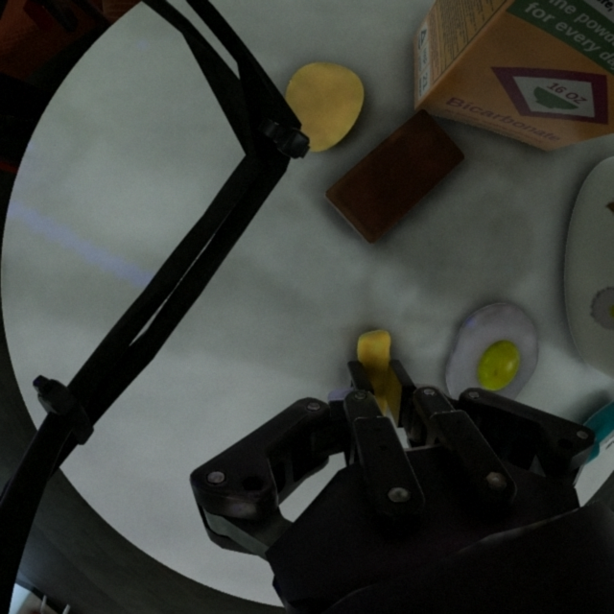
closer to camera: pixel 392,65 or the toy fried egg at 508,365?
pixel 392,65

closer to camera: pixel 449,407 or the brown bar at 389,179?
pixel 449,407

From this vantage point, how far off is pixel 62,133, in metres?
0.136 m

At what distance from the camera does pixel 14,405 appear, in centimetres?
102.8 cm

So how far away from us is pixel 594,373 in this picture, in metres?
0.168 m

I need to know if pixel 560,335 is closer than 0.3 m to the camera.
yes

